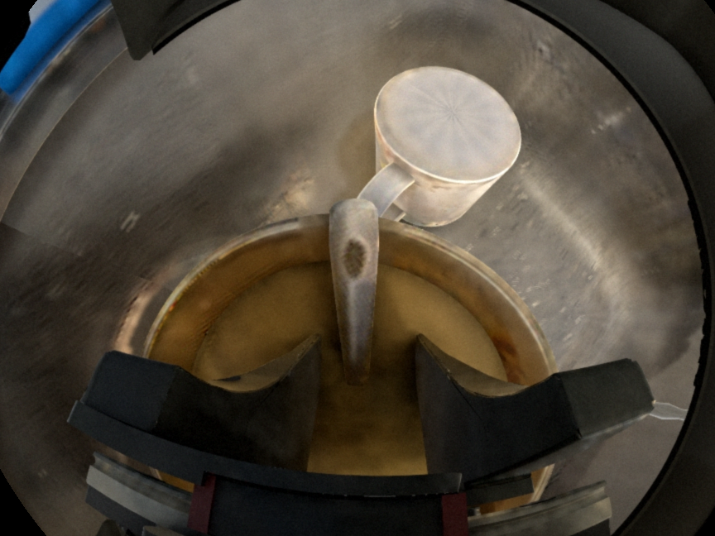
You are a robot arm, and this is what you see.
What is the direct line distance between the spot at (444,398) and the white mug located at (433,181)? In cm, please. 9.7 cm.
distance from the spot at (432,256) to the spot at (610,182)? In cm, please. 18.2 cm.
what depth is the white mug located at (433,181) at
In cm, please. 13.3 cm.
